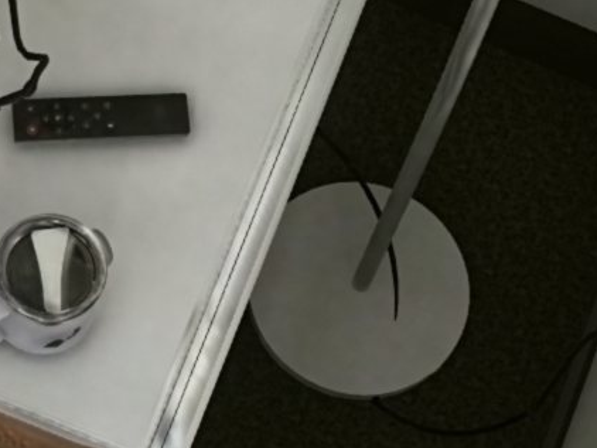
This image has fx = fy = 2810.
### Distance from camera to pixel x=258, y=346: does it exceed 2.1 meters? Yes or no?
Yes

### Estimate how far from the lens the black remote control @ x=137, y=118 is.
Approx. 2.42 meters

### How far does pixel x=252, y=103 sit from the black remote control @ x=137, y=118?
Approx. 0.11 meters

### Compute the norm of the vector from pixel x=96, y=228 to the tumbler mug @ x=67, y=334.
Approx. 0.13 meters

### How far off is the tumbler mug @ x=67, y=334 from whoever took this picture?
Approx. 2.30 meters

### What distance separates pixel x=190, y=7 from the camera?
Approx. 2.48 meters

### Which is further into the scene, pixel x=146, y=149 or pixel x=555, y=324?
Pixel x=555, y=324

